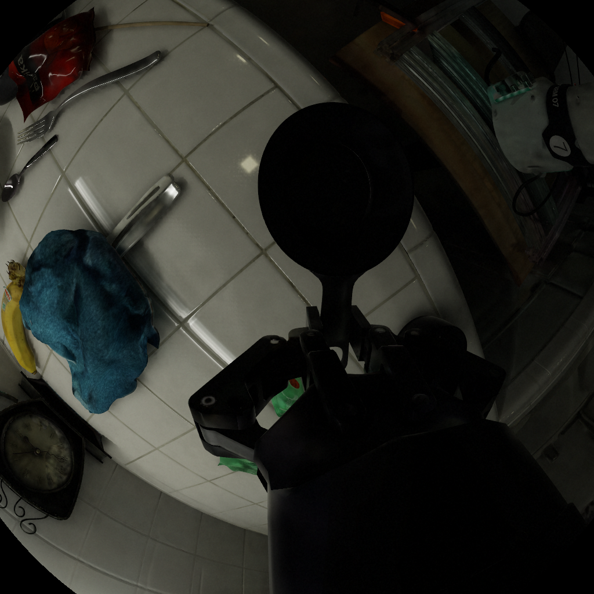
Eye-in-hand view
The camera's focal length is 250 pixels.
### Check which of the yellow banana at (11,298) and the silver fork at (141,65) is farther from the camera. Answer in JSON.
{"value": "yellow banana"}

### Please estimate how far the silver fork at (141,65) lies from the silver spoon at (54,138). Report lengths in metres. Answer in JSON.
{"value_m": 0.131}

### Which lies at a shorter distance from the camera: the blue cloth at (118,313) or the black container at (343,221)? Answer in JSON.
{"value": "black container"}

